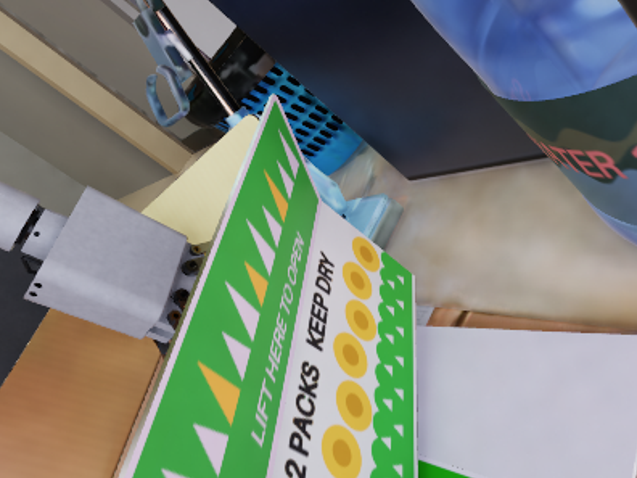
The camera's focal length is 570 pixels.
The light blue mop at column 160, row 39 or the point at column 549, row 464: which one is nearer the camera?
The point at column 549, row 464.
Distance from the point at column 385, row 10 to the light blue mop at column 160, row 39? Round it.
Roughly 0.34 m.
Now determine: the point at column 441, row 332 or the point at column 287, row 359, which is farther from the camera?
The point at column 441, row 332.
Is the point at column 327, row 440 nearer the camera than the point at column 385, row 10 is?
Yes.
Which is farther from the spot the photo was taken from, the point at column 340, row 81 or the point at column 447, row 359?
The point at column 340, row 81.
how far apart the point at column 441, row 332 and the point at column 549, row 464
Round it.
Roughly 0.16 m.
